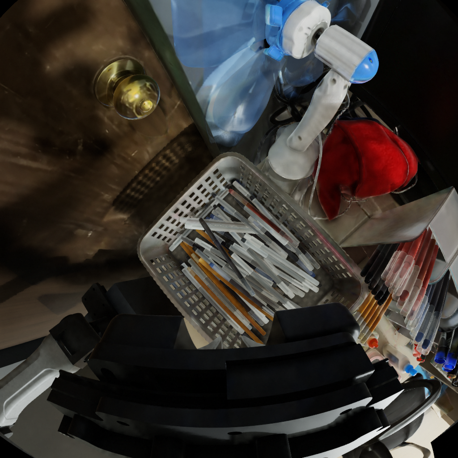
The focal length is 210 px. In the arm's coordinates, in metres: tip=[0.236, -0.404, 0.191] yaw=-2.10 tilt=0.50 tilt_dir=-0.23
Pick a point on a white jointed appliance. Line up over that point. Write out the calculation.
White jointed appliance: at (347, 58)
Spot straight below the gripper: (247, 295)
Error right in the picture: about 0.125 m
Error up in the picture: about 0.233 m
Picture right, in the arm's axes = (cos(yaw), sin(yaw)) = (cos(-2.10), sin(-2.10)) = (-0.505, -0.863)
Picture up, in the arm's axes = (-sin(yaw), cos(yaw)) = (0.863, -0.505)
Move = error right * picture right + error up * picture up = 0.125 * (-0.505, -0.863) + 0.233 * (0.863, -0.505) = (0.138, -0.226) m
New position = tip + move = (0.236, -0.404) + (0.138, -0.226) = (0.374, -0.630) m
Distance to move = sqrt(0.138^2 + (-0.226)^2) = 0.265 m
Already lined up (within 0.02 m)? 0.265 >= 0.02, so no
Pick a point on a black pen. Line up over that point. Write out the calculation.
Black pen: at (248, 287)
Spot straight below the gripper: (247, 295)
Error right in the picture: about 0.003 m
Error up in the picture: about 0.012 m
Picture right, in the arm's axes = (cos(yaw), sin(yaw)) = (cos(-2.10), sin(-2.10)) = (-0.505, -0.863)
Picture up, in the arm's axes = (-sin(yaw), cos(yaw)) = (0.863, -0.505)
Move = error right * picture right + error up * picture up = 0.003 * (-0.505, -0.863) + 0.012 * (0.863, -0.505) = (0.009, -0.009) m
New position = tip + move = (0.236, -0.404) + (0.009, -0.009) = (0.245, -0.413) m
Distance to move = sqrt(0.009^2 + (-0.009)^2) = 0.013 m
Already lined up (within 0.02 m)? 0.013 < 0.02, so yes
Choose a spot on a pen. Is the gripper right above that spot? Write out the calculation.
Pen: at (283, 235)
Spot straight below the gripper: (247, 295)
Error right in the picture: about 0.059 m
Error up in the picture: about 0.088 m
Picture right, in the arm's axes = (cos(yaw), sin(yaw)) = (cos(-2.10), sin(-2.10)) = (-0.505, -0.863)
Picture up, in the arm's axes = (-sin(yaw), cos(yaw)) = (0.863, -0.505)
Move = error right * picture right + error up * picture up = 0.059 * (-0.505, -0.863) + 0.088 * (0.863, -0.505) = (0.046, -0.095) m
New position = tip + move = (0.236, -0.404) + (0.046, -0.095) = (0.282, -0.499) m
Distance to move = sqrt(0.046^2 + (-0.095)^2) = 0.106 m
Lined up (within 0.02 m)? 0.106 >= 0.02, so no
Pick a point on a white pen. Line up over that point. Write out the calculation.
White pen: at (277, 280)
Spot straight below the gripper: (247, 295)
Error right in the picture: about 0.047 m
Error up in the picture: about 0.021 m
Picture right, in the arm's axes = (cos(yaw), sin(yaw)) = (cos(-2.10), sin(-2.10)) = (-0.505, -0.863)
Picture up, in the arm's axes = (-sin(yaw), cos(yaw)) = (0.863, -0.505)
Move = error right * picture right + error up * picture up = 0.047 * (-0.505, -0.863) + 0.021 * (0.863, -0.505) = (-0.006, -0.051) m
New position = tip + move = (0.236, -0.404) + (-0.006, -0.051) = (0.230, -0.455) m
Distance to move = sqrt((-0.006)^2 + (-0.051)^2) = 0.051 m
Already lined up (within 0.02 m)? 0.051 >= 0.02, so no
